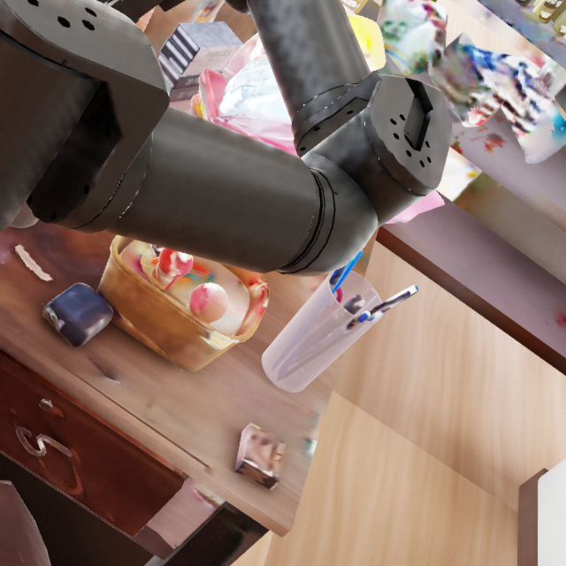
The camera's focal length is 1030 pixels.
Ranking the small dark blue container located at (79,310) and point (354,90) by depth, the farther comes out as the small dark blue container located at (79,310).
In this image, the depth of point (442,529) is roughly 2350 mm.
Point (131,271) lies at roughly 1013 mm from the camera.
